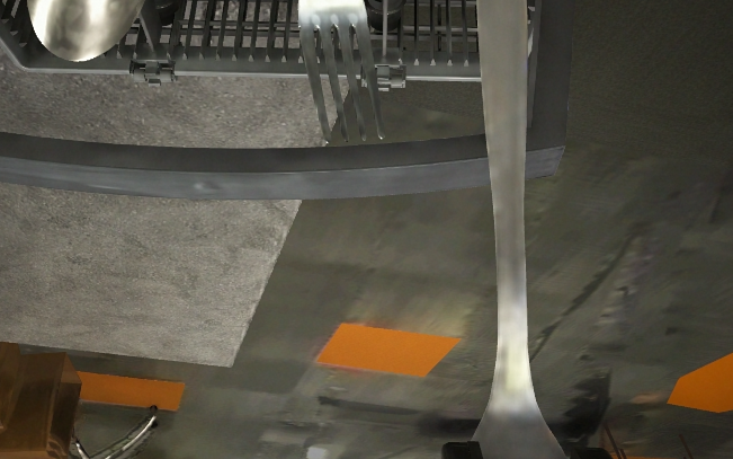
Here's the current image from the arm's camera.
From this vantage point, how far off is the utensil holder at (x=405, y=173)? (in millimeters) 231 millimeters.
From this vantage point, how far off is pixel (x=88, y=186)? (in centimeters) 24.0 centimeters.
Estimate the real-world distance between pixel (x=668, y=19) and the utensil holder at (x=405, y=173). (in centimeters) 179.9 centimeters.
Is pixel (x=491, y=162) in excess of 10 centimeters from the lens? Yes.
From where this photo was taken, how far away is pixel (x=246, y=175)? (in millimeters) 229 millimeters.
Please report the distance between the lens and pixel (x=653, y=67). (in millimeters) 1978 millimeters.
